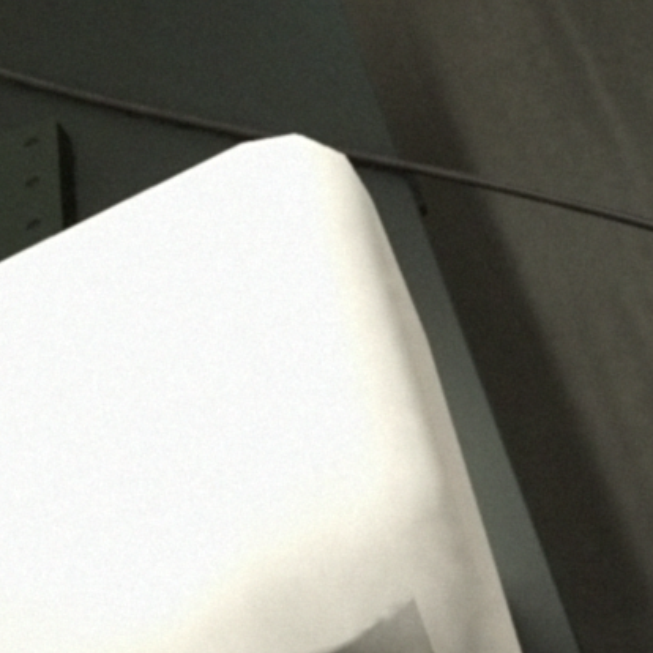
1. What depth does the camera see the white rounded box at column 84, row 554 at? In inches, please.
Around 3.1 in.
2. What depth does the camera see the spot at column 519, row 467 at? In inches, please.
Around 42.5 in.
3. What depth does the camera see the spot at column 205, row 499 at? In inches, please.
Around 3.1 in.
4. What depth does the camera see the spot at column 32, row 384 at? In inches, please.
Around 3.3 in.
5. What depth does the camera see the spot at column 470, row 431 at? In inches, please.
Around 11.5 in.
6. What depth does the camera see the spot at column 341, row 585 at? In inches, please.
Around 3.0 in.
